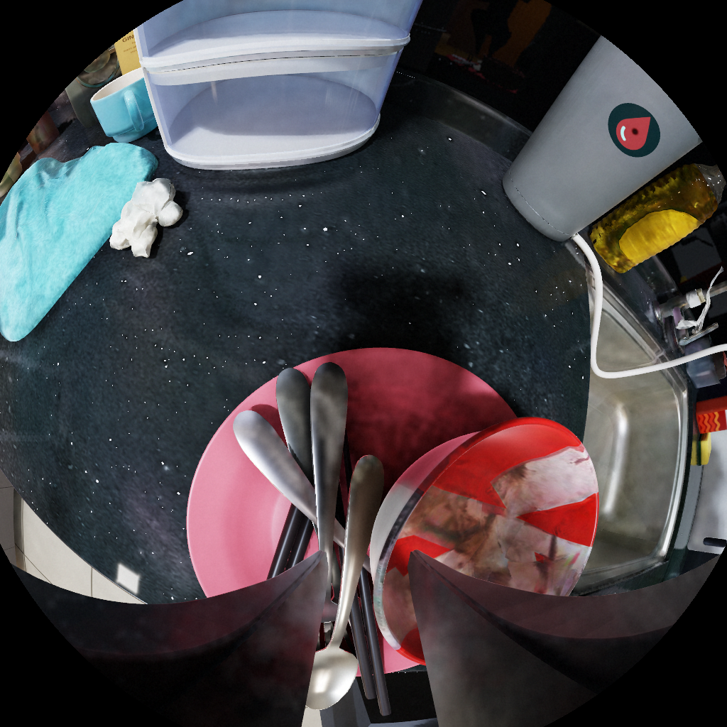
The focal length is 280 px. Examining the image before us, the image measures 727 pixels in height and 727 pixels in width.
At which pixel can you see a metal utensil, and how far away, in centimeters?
[325, 405], 12.5 centimeters

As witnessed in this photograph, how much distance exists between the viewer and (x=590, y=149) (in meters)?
0.130

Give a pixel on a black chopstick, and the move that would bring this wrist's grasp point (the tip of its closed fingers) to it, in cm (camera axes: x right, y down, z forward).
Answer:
(366, 608), offset (0.0, 6.9, 3.3)

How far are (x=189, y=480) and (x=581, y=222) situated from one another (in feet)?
1.330

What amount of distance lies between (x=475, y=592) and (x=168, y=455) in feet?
0.558

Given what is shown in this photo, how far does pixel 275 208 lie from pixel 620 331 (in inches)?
19.91

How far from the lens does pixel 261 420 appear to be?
0.118 m

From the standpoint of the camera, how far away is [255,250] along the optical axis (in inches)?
6.85

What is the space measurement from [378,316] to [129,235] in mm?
195

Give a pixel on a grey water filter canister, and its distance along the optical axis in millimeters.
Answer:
[559, 192], 187 millimeters

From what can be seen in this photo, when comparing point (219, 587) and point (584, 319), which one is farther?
point (584, 319)

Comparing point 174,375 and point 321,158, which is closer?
point 174,375

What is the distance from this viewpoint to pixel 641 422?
1.458 ft

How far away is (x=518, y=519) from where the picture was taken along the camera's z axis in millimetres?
143

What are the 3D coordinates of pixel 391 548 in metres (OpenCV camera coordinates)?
(0.009, 0.062, 0.079)

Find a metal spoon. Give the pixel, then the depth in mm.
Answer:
(329, 671), 96 mm

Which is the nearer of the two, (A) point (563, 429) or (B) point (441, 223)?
(A) point (563, 429)

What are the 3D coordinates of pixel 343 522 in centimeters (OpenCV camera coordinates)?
(-1.0, 7.9, 12.3)

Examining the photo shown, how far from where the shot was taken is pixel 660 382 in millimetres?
353

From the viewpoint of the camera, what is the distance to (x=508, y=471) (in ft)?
0.489

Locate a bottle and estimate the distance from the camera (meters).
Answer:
(640,230), 0.201 meters

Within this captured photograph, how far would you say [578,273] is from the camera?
0.252m
